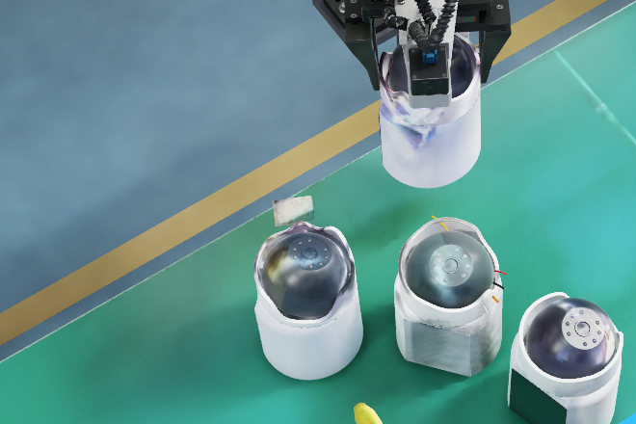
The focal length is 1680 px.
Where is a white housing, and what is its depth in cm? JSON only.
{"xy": [476, 331], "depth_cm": 140.2}
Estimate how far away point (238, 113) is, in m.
2.530
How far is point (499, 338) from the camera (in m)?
1.466
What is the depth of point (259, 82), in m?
2.556
